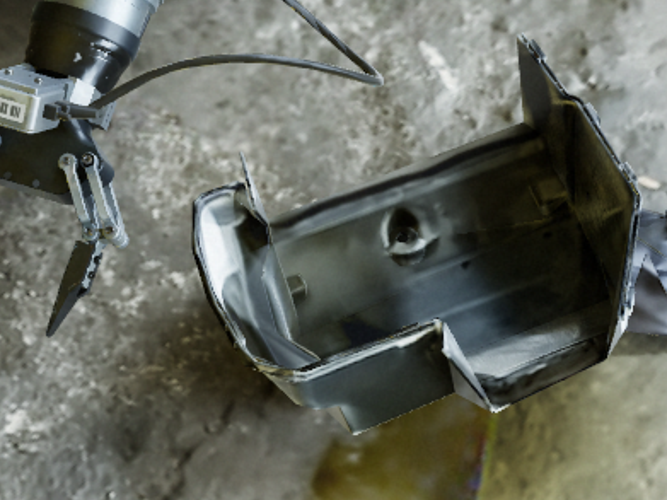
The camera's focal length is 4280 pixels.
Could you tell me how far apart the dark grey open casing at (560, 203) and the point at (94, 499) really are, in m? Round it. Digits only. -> 0.4
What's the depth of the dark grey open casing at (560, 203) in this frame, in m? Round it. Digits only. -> 2.9
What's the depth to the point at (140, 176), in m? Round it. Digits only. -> 2.9
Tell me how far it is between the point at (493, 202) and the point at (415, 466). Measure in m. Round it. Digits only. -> 0.2
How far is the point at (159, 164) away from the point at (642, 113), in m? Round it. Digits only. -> 0.3
